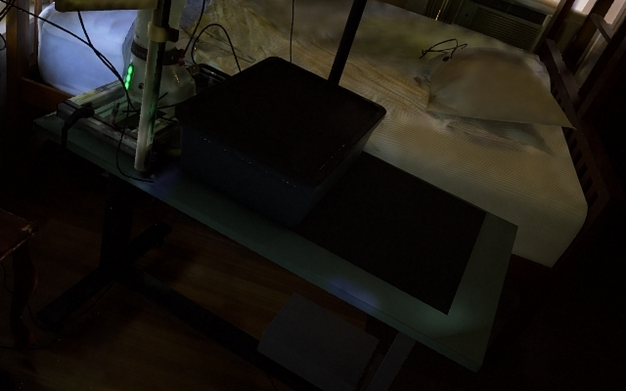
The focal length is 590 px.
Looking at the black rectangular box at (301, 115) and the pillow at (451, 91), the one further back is the pillow.
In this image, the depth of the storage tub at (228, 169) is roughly 1.39 meters.
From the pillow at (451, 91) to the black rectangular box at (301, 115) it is 0.93 meters.
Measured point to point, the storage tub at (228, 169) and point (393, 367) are 0.76 meters apart.
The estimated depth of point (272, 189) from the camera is 1.36 meters.
